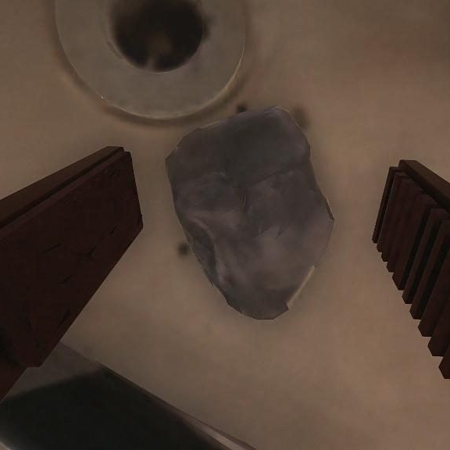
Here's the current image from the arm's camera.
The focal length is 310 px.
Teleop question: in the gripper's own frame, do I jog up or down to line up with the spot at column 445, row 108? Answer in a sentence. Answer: In the end effector's frame, pointing straight at the spot at column 445, row 108 requires the gripper to move up.
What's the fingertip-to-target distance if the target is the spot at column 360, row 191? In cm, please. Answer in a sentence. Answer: The spot at column 360, row 191 is located 4.1 cm from the end effector's fingertips.
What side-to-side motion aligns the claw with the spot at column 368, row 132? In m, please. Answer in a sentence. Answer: Measured sideways from the fingers, the position of the spot at column 368, row 132 is 0.034 m to the right.
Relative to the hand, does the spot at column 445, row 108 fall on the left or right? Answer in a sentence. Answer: Compared with the jaws, the spot at column 445, row 108 is off to the right.
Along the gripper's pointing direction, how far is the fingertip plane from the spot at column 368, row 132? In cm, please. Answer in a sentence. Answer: Moving straight along its axis, the tool tip reaches the level of the spot at column 368, row 132 after 3.2 cm.
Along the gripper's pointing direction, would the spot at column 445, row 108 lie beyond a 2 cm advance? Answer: yes
